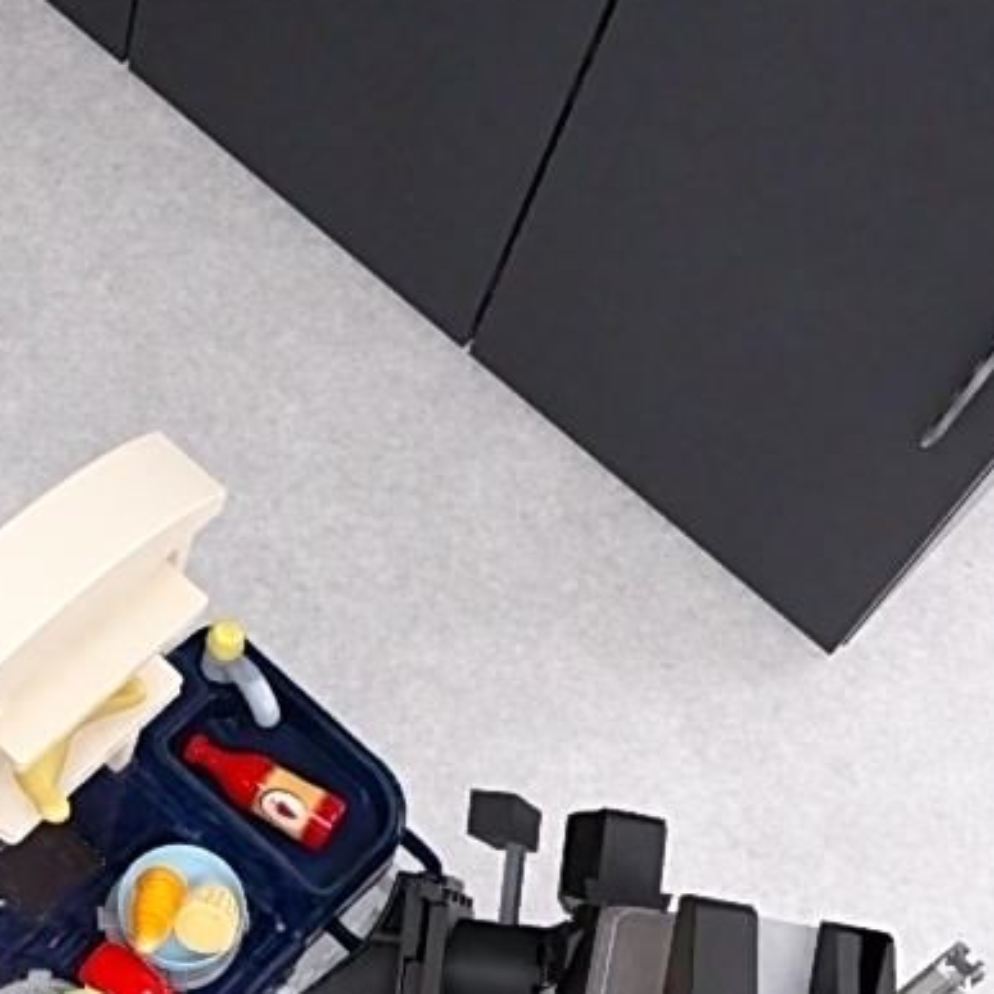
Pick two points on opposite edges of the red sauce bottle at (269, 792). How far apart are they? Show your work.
Real size ~ 10.0 cm
Edges: (187, 747), (333, 828)
Apparent size = sqrt((333 - 187)**2 + (828 - 747)**2) = 167 px
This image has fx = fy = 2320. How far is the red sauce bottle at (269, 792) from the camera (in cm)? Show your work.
Distance = focal length * real size / apparent size = 2320 * 10.0 / 167 = 138.9 cm
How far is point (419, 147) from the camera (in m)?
1.99
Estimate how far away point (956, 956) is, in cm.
104.8
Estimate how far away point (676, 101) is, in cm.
174.6
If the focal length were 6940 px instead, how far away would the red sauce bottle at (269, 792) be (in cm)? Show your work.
Distance = focal length * real size / apparent size = 6940 * 10.0 / 167 = 415.6 cm
